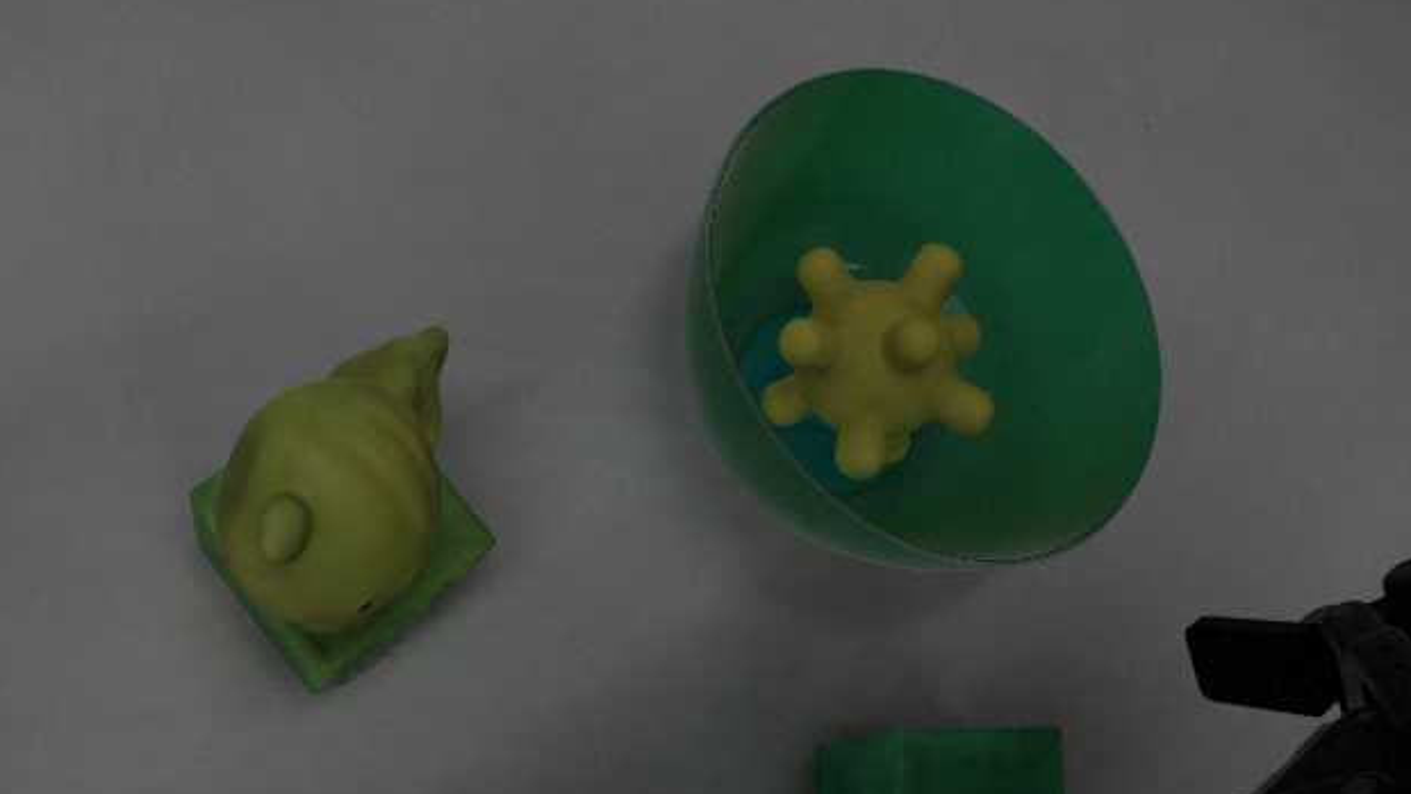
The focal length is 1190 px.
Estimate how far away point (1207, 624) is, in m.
0.257
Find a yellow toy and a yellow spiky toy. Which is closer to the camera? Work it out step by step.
Yellow toy: pixel (335, 501), depth: about 19.2 cm
Yellow spiky toy: pixel (886, 365), depth: about 34.0 cm
Compare the depths: 19.2 < 34.0
Closer to the camera: yellow toy
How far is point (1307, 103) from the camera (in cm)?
57.8
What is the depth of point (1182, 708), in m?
0.398
